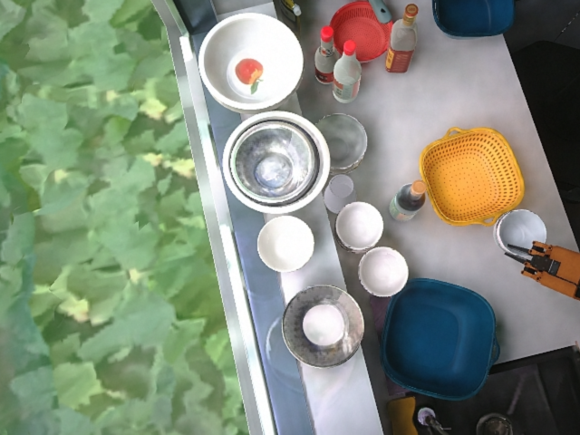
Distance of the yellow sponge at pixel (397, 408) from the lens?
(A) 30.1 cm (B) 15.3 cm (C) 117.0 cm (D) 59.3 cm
C
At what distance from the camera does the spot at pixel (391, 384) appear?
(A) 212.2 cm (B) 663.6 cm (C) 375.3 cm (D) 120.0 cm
D
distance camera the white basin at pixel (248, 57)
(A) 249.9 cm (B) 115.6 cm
B
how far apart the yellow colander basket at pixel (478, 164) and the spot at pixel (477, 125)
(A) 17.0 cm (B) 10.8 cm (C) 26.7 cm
B
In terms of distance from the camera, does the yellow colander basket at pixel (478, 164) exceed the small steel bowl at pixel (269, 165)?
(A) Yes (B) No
A
